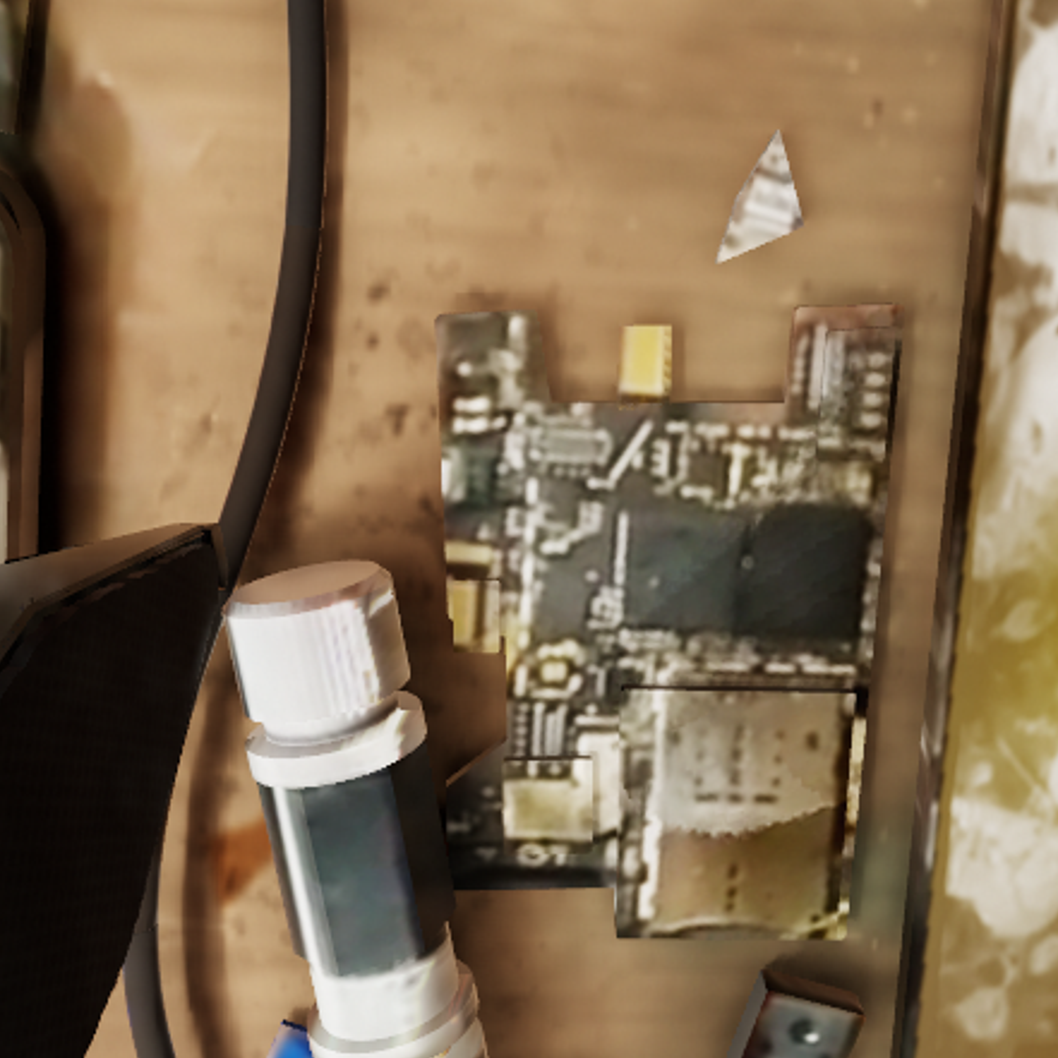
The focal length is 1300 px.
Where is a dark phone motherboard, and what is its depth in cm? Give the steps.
Pixel: (692, 656)
Endpoints: (669, 326), (669, 937)
Size in the image = 937 - 326 = 611 px
True size: about 6.5 cm
Distance = focal length * true size / size in the image = 1300 * 6.5 / 611 = 13.8 cm
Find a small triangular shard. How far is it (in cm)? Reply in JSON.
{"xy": [766, 190], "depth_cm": 12.8}
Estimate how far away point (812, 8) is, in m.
0.13
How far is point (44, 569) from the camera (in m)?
0.08
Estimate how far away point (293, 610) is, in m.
0.12
